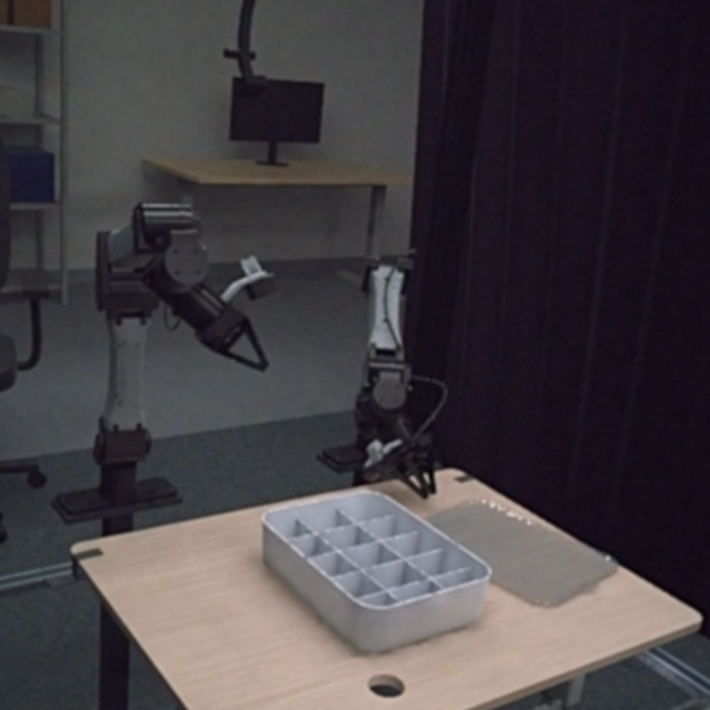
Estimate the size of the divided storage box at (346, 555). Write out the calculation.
Physical size: about 33.8 cm
Endpoints: (277, 508), (453, 628)
Apparent size = sqrt((453 - 277)^2 + (628 - 508)^2) = 213 px
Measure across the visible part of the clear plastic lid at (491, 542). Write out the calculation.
Physical size: about 31.7 cm
Endpoints: (428, 513), (592, 590)
Apparent size = sqrt((592 - 428)^2 + (590 - 513)^2) = 181 px
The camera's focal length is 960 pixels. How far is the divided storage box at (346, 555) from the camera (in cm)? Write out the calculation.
Distance = focal length * physical size / apparent size = 960 * 33.8 / 213 = 152.3 cm
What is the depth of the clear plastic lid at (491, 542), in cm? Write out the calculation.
Distance = focal length * physical size / apparent size = 960 * 31.7 / 181 = 168.1 cm
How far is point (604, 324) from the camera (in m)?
2.703
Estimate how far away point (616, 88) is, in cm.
255.6
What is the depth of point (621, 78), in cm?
252.1
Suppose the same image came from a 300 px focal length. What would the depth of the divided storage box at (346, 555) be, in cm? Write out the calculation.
Distance = focal length * physical size / apparent size = 300 * 33.8 / 213 = 47.6 cm
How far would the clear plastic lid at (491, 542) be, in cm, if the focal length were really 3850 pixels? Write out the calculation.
Distance = focal length * physical size / apparent size = 3850 * 31.7 / 181 = 674.3 cm
